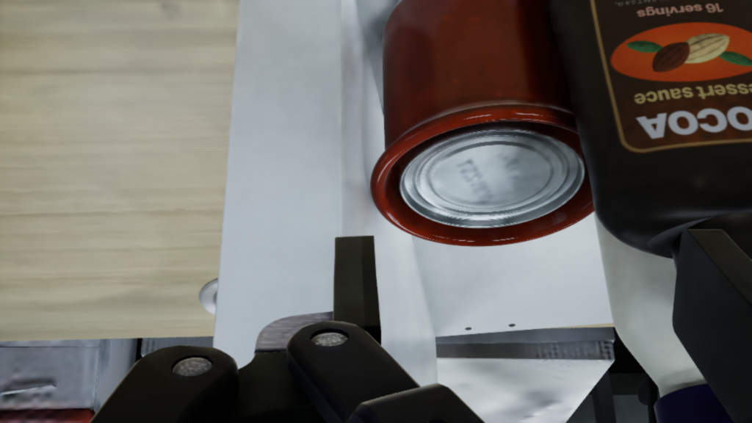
If the end effector should aim straight at the surface at <747, 86>, what in-plane move is needed? Reply in plain English.
You'd go 8.7 centimetres to the right and 1.2 centimetres up.
i need the depth for the surface at <208, 226>
Reply in plain English.
Roughly 58.5 centimetres from the viewpoint.
How long is a straight line from the fingertips to the surface at <702, 89>? Reply in plain English.
About 12.8 centimetres from the surface at <702, 89>.
